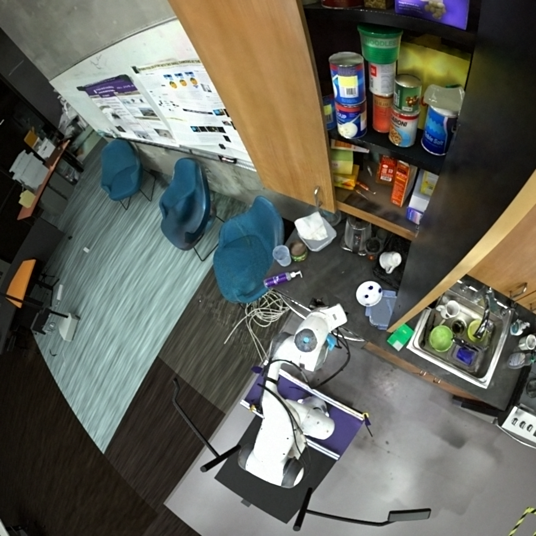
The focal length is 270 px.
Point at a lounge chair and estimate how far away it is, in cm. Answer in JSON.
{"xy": [246, 244], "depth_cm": 217.4}
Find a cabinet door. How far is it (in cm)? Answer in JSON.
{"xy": [279, 52], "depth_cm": 45.3}
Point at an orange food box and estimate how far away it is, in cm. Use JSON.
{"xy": [403, 179], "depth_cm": 75.2}
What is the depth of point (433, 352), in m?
1.251
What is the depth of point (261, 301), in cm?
243.3
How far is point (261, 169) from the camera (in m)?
1.011
